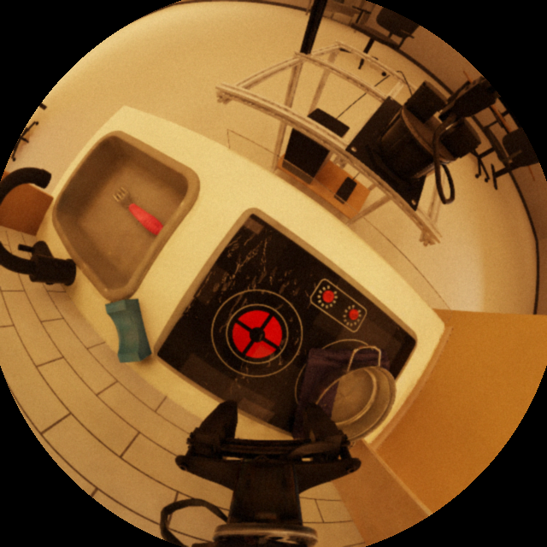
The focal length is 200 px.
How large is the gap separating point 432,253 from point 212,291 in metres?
1.386

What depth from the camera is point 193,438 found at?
86 mm

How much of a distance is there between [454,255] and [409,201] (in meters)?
1.408

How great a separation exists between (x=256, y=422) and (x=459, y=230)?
1.843 m

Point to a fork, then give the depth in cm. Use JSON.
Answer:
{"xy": [153, 226], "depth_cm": 23.4}

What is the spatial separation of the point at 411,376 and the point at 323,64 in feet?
2.100

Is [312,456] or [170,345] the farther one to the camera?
[170,345]

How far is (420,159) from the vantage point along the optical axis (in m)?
0.174

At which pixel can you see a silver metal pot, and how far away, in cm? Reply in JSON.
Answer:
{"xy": [356, 393], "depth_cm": 18.1}

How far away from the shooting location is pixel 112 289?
0.579 ft

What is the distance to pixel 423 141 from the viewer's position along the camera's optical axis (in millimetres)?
146

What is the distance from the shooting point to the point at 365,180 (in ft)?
3.229

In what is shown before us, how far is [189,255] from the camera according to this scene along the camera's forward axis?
190mm

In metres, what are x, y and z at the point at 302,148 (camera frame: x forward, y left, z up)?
(0.646, -0.109, 0.475)

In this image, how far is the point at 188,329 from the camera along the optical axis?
0.180 m

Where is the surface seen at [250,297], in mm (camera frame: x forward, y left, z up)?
(190, 22, -23)

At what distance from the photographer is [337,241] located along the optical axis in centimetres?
20.9

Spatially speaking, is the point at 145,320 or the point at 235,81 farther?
the point at 235,81

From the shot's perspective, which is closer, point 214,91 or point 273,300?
point 273,300
